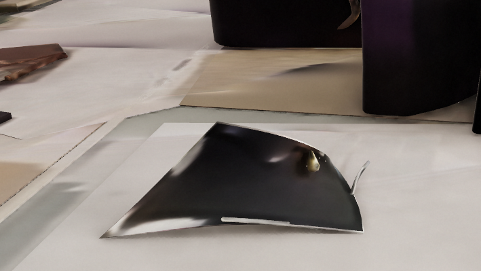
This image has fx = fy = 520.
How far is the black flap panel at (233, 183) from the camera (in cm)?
52.0
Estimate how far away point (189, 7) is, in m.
1.729
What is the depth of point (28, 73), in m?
1.132
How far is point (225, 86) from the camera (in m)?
0.967
